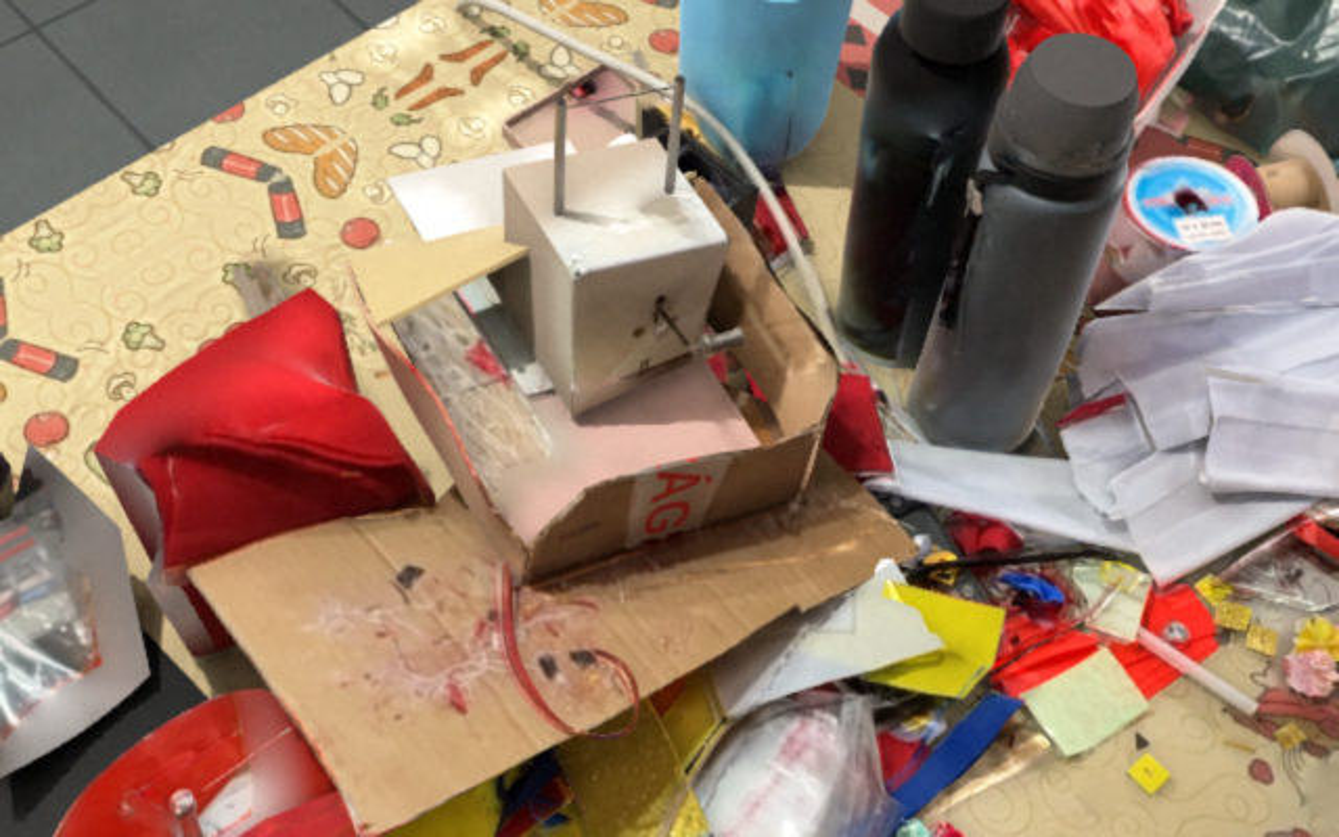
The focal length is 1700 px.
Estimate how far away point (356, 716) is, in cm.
69.8
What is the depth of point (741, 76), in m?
0.965
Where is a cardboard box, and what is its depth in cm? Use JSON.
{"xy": [540, 509], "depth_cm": 79.3}
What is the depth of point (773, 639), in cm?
80.6
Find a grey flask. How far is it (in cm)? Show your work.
Position in the image: (1015, 306)
Edge pixels: (946, 280), (1078, 318)
Apparent size = √((1078 - 946)² + (318 - 280)²) = 137 px
Real size ≈ 7.1 cm
Distance = focal length · real size / apparent size = 1700 · 7.1 / 137 = 88.1 cm
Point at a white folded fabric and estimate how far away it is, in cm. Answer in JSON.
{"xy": [1241, 293], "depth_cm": 91.4}
